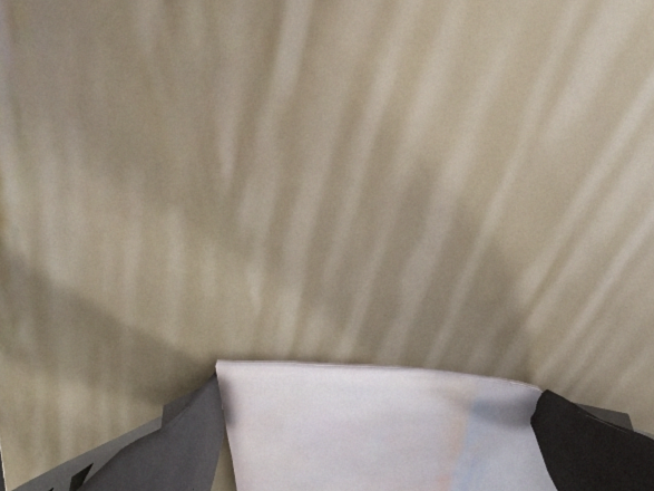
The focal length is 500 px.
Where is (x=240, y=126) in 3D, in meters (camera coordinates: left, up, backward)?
(0.011, 0.015, -0.062)

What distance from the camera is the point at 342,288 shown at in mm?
75

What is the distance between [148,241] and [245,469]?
0.166 feet

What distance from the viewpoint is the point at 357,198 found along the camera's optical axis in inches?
2.63

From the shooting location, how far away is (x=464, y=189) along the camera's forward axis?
0.065m

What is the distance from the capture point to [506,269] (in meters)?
0.072

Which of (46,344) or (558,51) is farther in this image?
(46,344)

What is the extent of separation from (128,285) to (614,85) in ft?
0.235

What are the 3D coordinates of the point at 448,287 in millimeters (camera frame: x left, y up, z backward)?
(-18, -6, -75)

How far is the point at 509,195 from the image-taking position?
0.066 meters

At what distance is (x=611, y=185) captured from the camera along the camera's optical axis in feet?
0.211

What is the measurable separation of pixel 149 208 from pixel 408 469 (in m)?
0.066

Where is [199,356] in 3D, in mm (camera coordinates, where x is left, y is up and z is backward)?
(21, -18, -84)

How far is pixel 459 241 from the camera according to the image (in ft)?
0.230

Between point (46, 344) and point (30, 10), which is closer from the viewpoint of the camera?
point (30, 10)

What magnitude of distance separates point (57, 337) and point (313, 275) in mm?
44

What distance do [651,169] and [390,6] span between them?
4.0 centimetres

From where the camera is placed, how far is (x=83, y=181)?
6.7 cm

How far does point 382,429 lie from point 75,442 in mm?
58

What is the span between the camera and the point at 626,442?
0.064 metres
